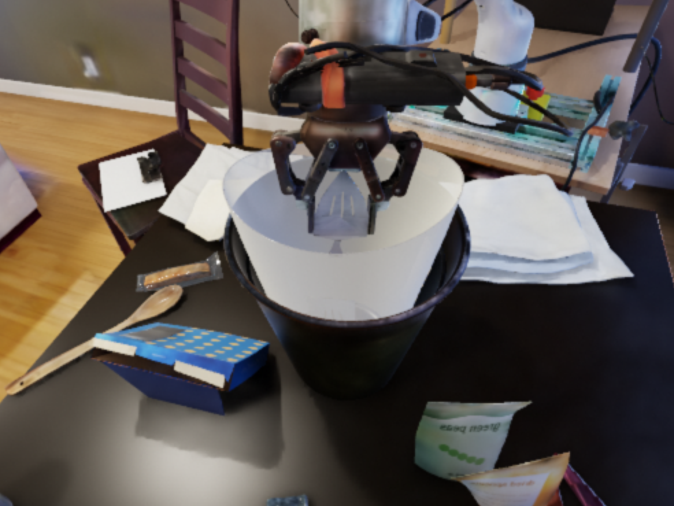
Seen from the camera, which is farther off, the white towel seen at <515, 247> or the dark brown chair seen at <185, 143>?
The dark brown chair
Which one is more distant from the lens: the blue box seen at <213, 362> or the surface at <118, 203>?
The surface at <118, 203>
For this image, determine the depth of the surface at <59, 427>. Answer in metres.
0.629 m
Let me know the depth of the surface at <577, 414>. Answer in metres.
0.659 m
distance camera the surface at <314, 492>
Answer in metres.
0.584 m
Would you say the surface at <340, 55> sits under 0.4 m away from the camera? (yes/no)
Yes
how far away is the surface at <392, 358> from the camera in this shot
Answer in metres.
0.558 m
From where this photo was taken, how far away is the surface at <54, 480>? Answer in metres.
0.582 m
